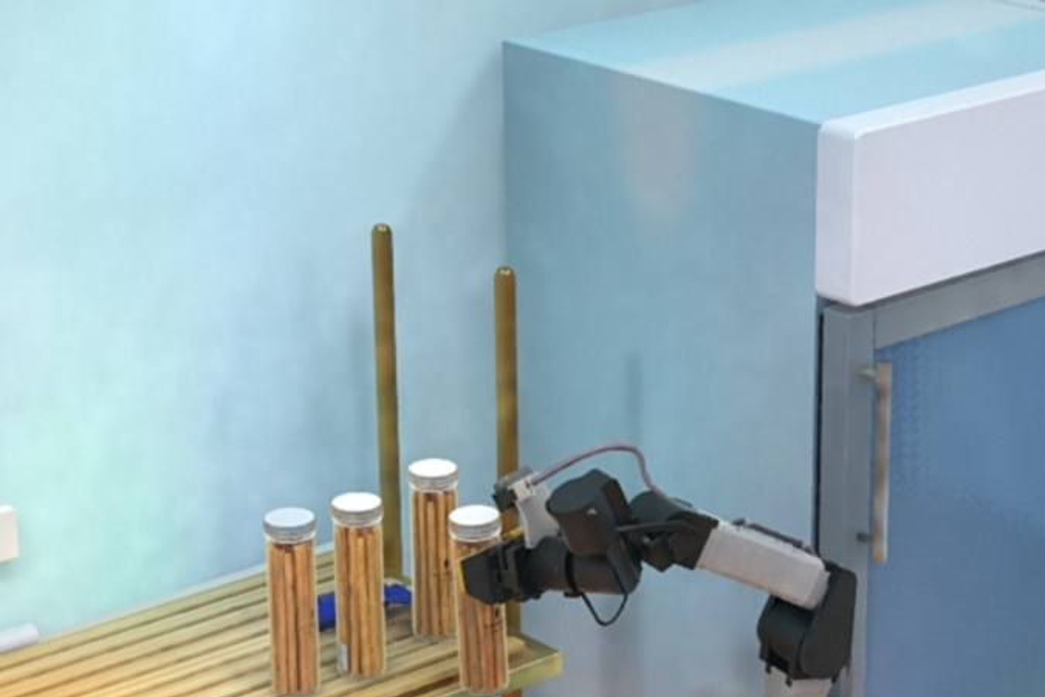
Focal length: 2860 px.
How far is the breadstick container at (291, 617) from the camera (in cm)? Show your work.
True span ≈ 5.2 cm
Edge pixels: (268, 616), (317, 614)
Span in pixels = √((317 - 268)² + (616 - 614)²) = 49 px
Distance = focal length · true span / span in pixels = 2860 · 5.2 / 49 = 303.5 cm
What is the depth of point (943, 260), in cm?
321.9
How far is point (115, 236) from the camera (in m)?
3.20
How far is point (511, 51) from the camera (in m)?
3.47
